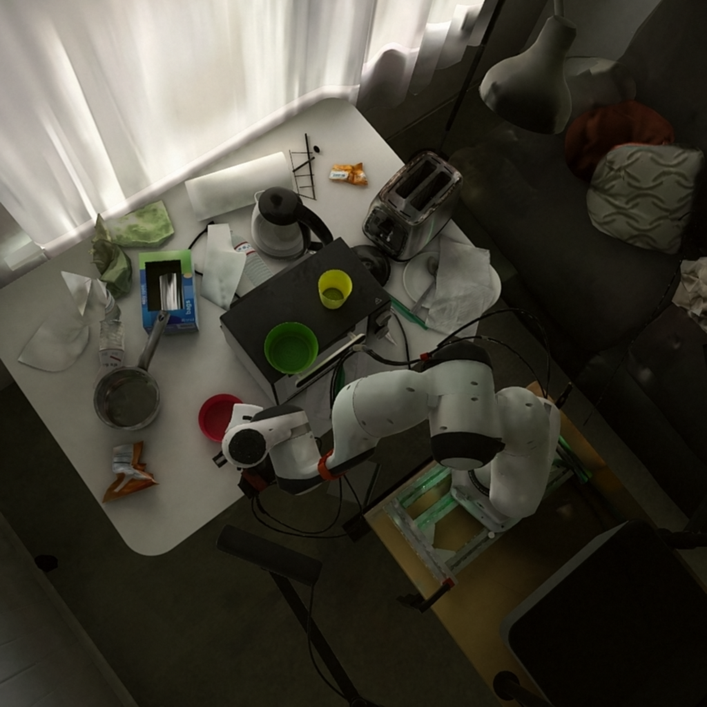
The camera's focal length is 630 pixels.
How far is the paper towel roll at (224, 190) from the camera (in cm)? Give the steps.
Real size ≈ 27.3 cm
Opposite edges: (190, 201), (289, 170)
Apparent size = √((289 − 190)² + (201 − 170)²) = 104 px
Depth = focal length × real size / apparent size = 630 × 27.3 / 104 = 165.4 cm
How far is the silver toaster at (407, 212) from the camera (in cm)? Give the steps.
Real size ≈ 28.6 cm
Opposite edges: (377, 246), (451, 165)
Apparent size = √((451 − 377)² + (246 − 165)²) = 110 px
Depth = focal length × real size / apparent size = 630 × 28.6 / 110 = 163.8 cm
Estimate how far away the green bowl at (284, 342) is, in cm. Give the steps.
Real size ≈ 11.9 cm
Opposite edges: (272, 366), (309, 329)
Apparent size = √((309 − 272)² + (366 − 329)²) = 52 px
Depth = focal length × real size / apparent size = 630 × 11.9 / 52 = 144.2 cm
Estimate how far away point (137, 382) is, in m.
1.58
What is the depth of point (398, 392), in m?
1.01
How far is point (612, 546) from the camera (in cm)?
164.6
